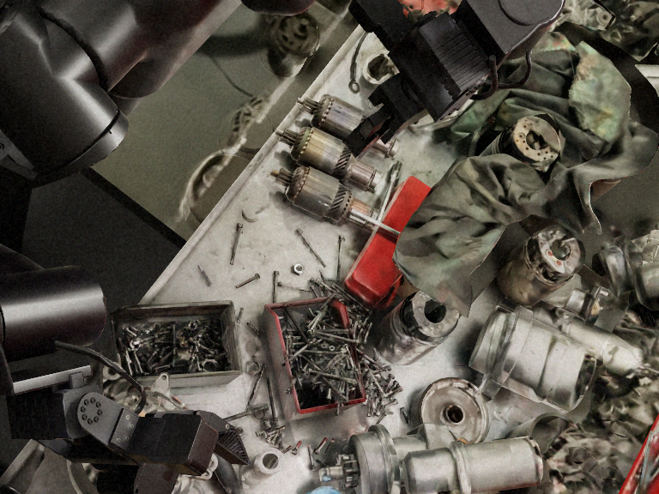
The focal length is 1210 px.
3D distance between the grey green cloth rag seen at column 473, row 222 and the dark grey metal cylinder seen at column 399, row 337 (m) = 0.2
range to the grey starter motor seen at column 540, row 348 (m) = 1.6
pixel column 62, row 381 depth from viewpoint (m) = 1.1
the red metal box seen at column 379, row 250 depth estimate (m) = 1.7
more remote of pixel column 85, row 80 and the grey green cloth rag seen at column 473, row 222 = grey green cloth rag seen at column 473, row 222
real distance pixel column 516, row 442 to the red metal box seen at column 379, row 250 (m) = 0.3
